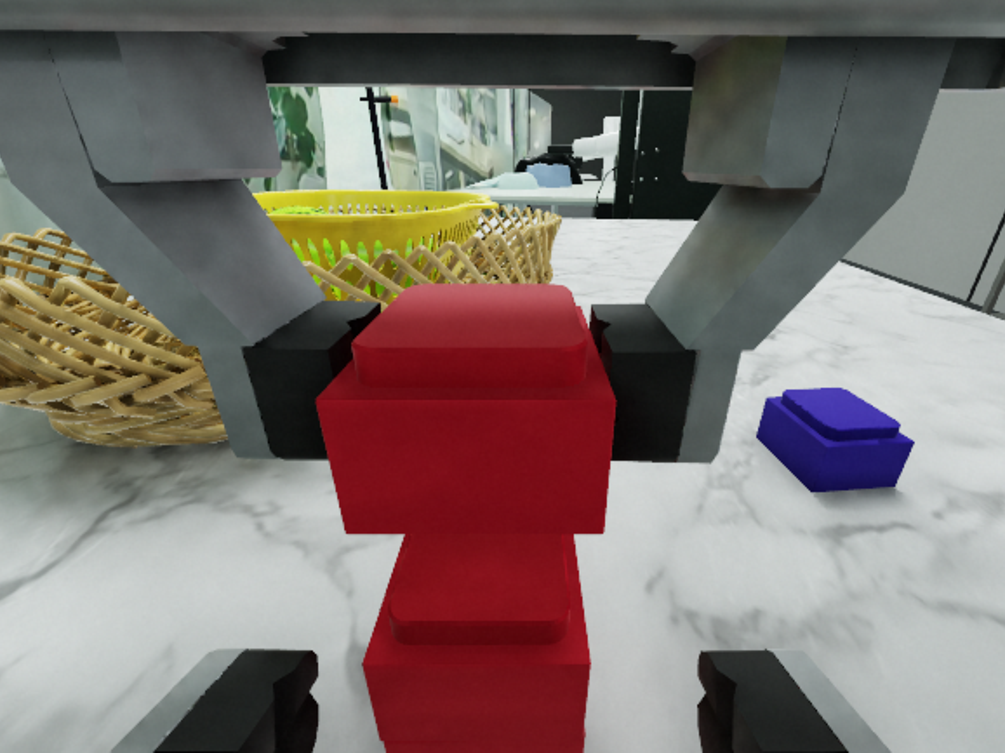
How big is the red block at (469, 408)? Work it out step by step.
True size ~ 3.1 cm
Opposite edges: (316, 408), (615, 408)
Size in the image = 615 - 316 = 299 px
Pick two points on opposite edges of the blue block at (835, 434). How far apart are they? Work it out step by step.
True size ~ 3.9 cm
Opposite edges: (835, 387), (835, 490)
Size in the image = 490 - 387 = 103 px
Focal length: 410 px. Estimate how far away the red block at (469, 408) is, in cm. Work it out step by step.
Distance = focal length * true size / size in the image = 410 * 3.1 / 299 = 4.3 cm
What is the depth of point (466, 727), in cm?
6.2
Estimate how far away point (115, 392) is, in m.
0.126
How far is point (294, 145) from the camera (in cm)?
82.9
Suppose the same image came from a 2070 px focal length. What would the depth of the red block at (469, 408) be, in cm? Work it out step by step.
Distance = focal length * true size / size in the image = 2070 * 3.1 / 299 = 21.5 cm
